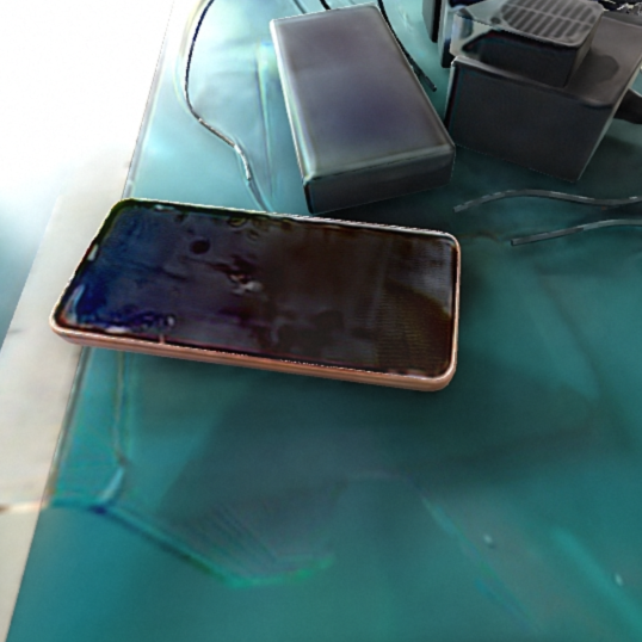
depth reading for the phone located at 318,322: 6.4 inches
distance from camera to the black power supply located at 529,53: 7.2 inches
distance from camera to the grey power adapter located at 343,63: 9.6 inches
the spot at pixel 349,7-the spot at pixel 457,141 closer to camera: the spot at pixel 457,141
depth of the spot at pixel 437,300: 6.5 inches
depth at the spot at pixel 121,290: 7.0 inches
